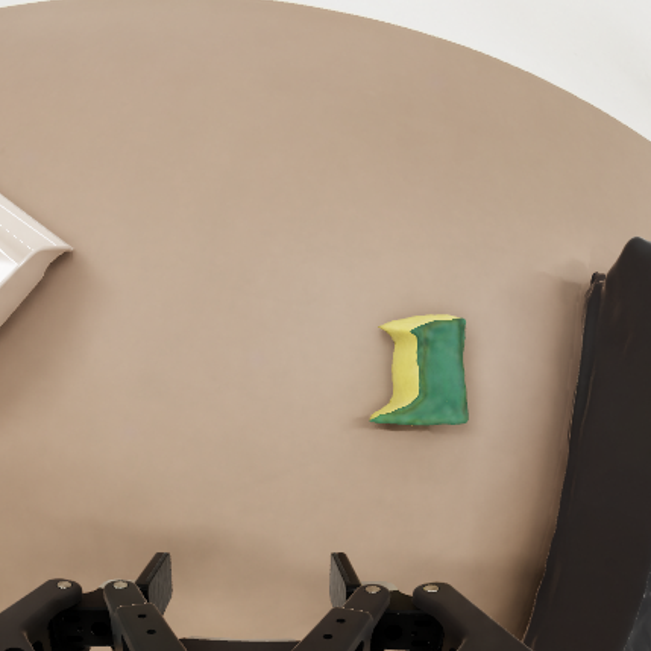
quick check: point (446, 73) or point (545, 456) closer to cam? Point (545, 456) is in front.
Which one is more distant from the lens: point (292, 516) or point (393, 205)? Point (393, 205) is deeper.
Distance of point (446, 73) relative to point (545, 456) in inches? Approximately 12.4 inches.
